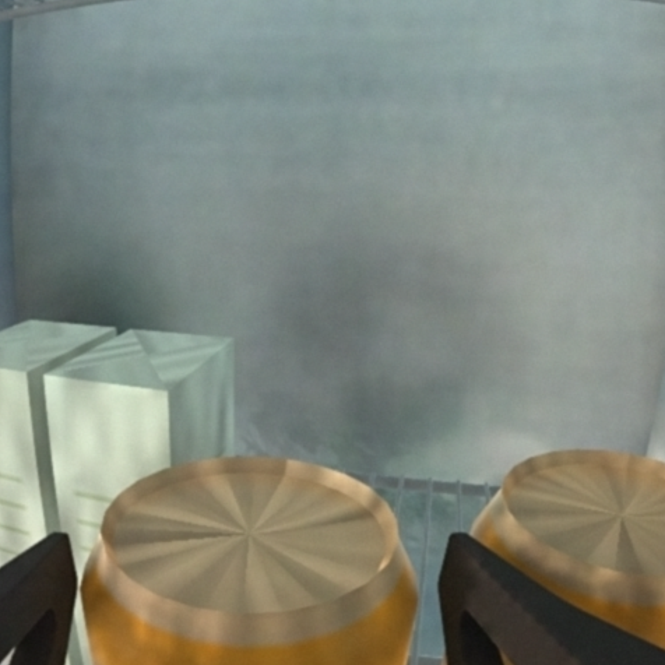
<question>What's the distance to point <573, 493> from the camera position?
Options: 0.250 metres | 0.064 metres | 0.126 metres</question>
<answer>0.126 metres</answer>
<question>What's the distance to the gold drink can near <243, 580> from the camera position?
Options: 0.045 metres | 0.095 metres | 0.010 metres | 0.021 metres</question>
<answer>0.095 metres</answer>
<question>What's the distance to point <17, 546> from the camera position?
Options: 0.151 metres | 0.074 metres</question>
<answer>0.151 metres</answer>
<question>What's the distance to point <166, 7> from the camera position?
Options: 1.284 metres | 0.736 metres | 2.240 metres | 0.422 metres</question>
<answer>0.422 metres</answer>
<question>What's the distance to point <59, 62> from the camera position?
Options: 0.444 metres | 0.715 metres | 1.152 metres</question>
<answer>0.444 metres</answer>
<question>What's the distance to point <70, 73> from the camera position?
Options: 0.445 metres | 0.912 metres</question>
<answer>0.445 metres</answer>
